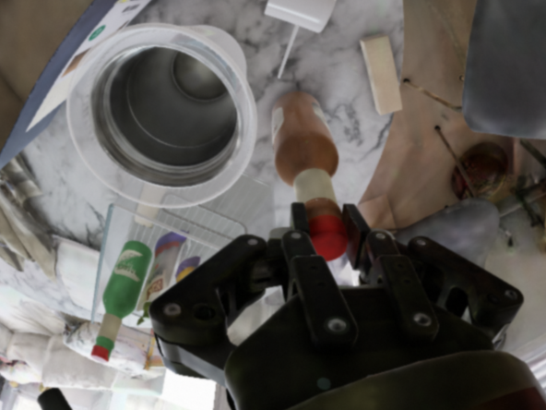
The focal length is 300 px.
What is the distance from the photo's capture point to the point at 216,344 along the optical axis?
0.080 meters

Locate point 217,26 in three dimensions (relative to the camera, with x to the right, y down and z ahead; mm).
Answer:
(-49, -160, 234)

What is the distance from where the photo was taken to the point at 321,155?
20.1 centimetres

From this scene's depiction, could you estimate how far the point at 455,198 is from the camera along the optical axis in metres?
1.311

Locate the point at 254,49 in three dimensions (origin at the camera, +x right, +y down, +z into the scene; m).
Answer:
(-0.017, -0.142, 0.249)

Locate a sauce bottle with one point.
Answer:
(294, 122)

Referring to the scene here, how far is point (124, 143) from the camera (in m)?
0.188

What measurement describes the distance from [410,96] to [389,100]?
895mm

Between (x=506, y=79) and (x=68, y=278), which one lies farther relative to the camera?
(x=506, y=79)

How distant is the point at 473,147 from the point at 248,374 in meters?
1.411

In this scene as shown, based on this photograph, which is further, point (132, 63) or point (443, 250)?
point (132, 63)

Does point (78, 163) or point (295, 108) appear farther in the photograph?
point (78, 163)

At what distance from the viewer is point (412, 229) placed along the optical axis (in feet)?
2.706

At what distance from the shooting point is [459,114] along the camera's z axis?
1.033 metres

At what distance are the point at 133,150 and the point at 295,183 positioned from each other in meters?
0.115

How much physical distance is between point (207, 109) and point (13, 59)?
0.839 feet

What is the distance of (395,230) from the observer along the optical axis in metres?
1.439

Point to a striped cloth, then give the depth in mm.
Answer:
[4,234], 338 mm

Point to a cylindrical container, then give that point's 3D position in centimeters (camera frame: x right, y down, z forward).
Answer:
[183, 102], at (-8.4, -9.5, 26.2)

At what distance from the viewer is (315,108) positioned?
0.248m
